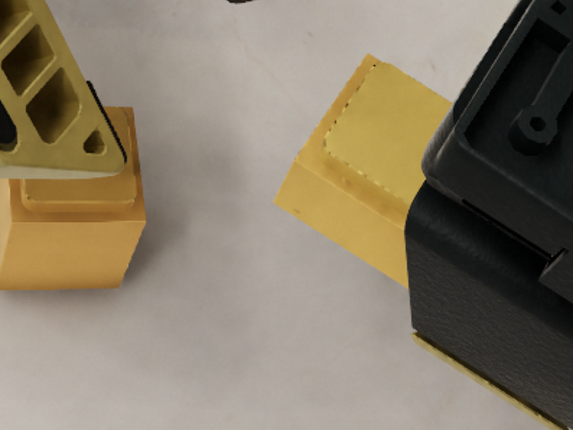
- Compared with the surface at (230, 22), is the surface at (479, 68) farther from the camera? Yes or no?
- No
- Where along the depth axis is the surface at (292, 365), counting from the camera?
- Its depth is about 39.0 cm.
- What's the camera's distance to the surface at (205, 273)?
- The depth is 39.6 cm.
- What depth would a depth sensor at the camera report for the surface at (211, 231)?
- 40.2 cm or so.
- The surface at (565, 189): less than 40 cm from camera? Yes or no?
- Yes
- I'd like the distance from the camera to the surface at (85, 183).
- Maybe 34.8 cm.
